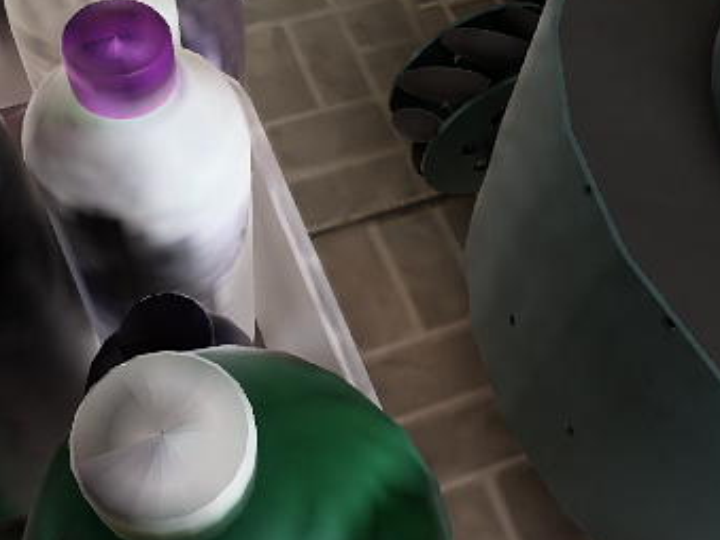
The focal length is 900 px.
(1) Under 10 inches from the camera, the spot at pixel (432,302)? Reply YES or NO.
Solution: NO
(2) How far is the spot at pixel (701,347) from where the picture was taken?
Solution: 13.9 inches
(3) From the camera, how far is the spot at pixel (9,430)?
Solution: 15.9 inches
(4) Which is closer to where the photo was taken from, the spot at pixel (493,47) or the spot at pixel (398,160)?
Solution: the spot at pixel (493,47)
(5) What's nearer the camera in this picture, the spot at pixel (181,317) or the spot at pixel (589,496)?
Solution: the spot at pixel (181,317)
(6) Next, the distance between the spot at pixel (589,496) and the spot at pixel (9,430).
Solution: 11.8 inches
